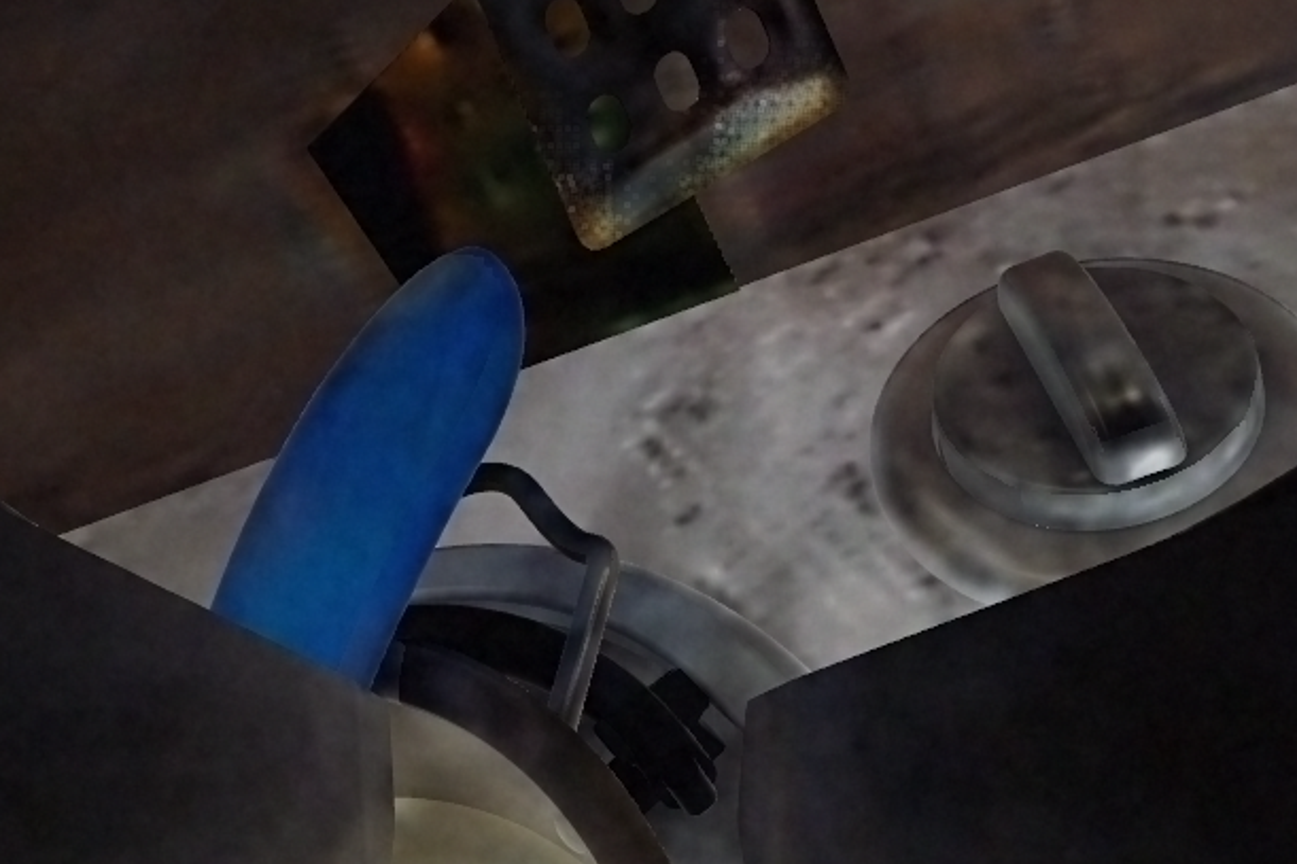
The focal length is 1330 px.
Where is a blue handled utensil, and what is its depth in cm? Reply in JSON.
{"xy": [419, 398], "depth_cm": 11.8}
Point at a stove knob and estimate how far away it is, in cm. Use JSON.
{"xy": [1123, 404], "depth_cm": 14.2}
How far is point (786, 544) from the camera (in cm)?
17.2
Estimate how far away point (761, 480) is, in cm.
18.1
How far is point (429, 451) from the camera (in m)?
0.117
